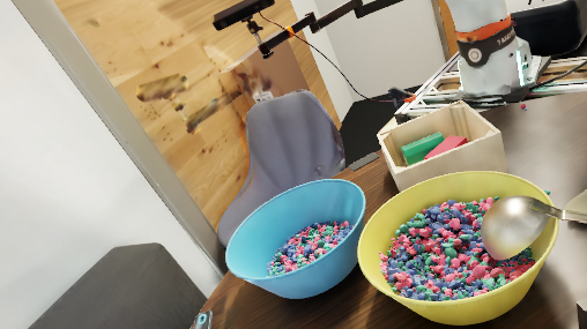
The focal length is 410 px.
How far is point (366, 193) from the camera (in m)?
0.596
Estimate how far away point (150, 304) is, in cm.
138.0
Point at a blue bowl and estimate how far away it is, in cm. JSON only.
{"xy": [336, 196], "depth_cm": 52.6}
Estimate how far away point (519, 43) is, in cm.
91.9
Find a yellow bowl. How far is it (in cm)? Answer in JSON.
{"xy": [468, 314], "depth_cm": 31.9}
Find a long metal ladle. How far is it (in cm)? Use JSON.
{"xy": [513, 236], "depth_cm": 32.5}
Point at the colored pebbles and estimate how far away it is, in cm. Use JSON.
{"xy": [455, 255], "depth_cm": 39.4}
